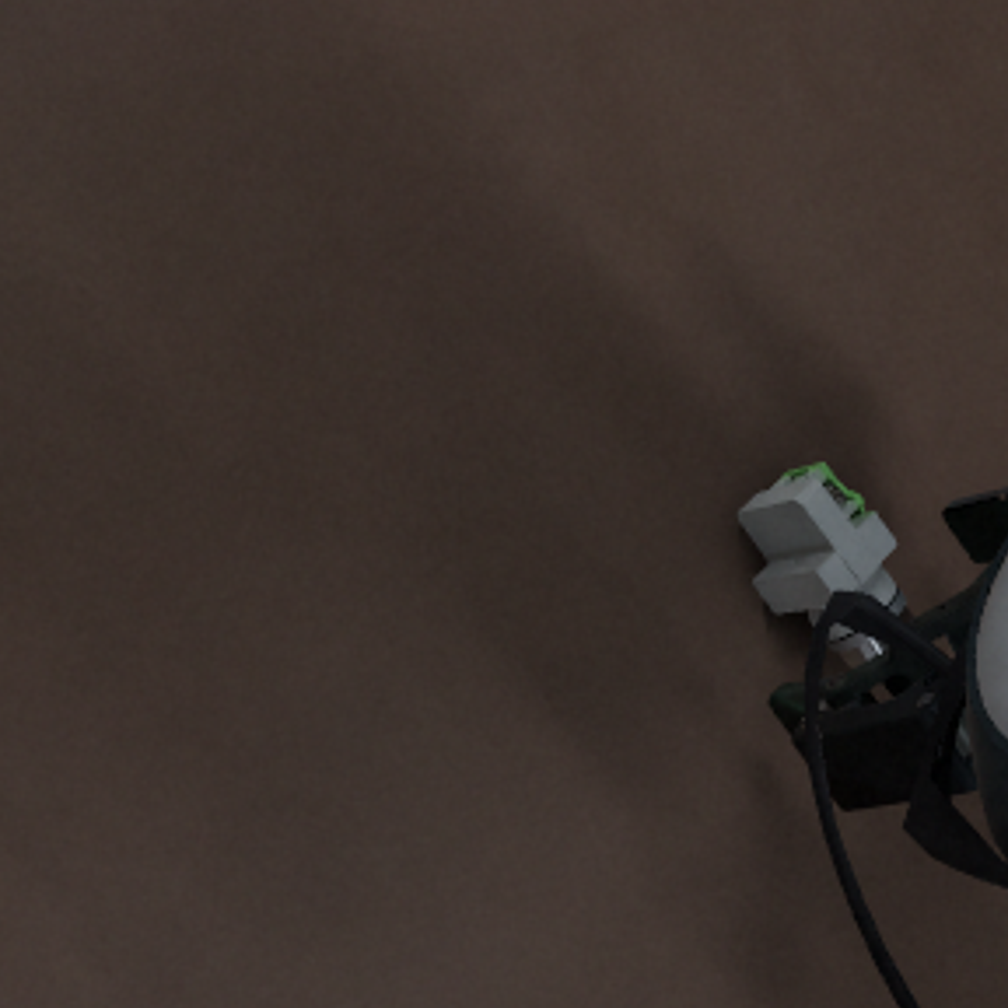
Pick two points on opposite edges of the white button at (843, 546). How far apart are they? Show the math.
True size ≈ 4.2 cm
Endpoints: (767, 565), (892, 535)
Size in pixels = √((892 − 767)² + (565 − 535)²) = 129 px
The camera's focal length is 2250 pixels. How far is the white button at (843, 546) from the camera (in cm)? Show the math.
Distance = focal length × true size / size in pixels = 2250 × 4.2 / 129 = 73.3 cm
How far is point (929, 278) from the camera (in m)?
0.768
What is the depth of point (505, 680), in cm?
66.5
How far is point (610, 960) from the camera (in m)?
0.672
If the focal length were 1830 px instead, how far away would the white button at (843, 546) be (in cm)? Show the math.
Distance = focal length × true size / size in pixels = 1830 × 4.2 / 129 = 59.6 cm
